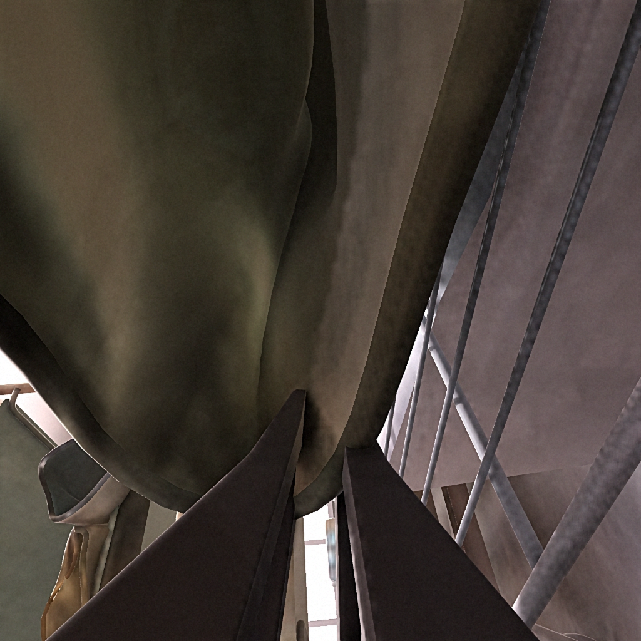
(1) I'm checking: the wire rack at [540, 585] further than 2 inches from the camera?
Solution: yep
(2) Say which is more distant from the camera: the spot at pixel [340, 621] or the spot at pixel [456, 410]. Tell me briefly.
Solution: I think the spot at pixel [456, 410].
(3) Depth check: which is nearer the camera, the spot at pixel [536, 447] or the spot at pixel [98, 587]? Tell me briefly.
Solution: The spot at pixel [536, 447], it seems.
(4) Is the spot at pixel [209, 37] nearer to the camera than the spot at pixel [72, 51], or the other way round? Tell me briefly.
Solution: The spot at pixel [72, 51].
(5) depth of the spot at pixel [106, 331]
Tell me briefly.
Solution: About 3.7 inches.
